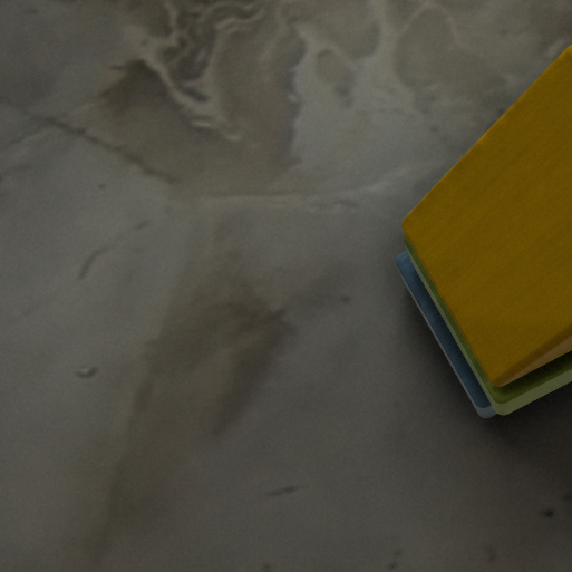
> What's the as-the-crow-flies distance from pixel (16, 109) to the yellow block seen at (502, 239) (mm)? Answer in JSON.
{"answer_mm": 119}
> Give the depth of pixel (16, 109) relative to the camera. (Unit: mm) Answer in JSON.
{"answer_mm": 203}
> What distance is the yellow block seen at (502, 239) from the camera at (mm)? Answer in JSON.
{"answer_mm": 127}
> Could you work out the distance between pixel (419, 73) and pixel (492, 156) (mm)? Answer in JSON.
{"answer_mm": 62}
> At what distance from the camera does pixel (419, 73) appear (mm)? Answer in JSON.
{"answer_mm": 184}
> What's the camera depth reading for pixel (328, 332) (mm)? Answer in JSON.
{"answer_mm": 175}
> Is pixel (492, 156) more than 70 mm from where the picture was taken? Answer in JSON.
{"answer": true}
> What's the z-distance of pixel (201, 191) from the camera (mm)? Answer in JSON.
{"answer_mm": 188}
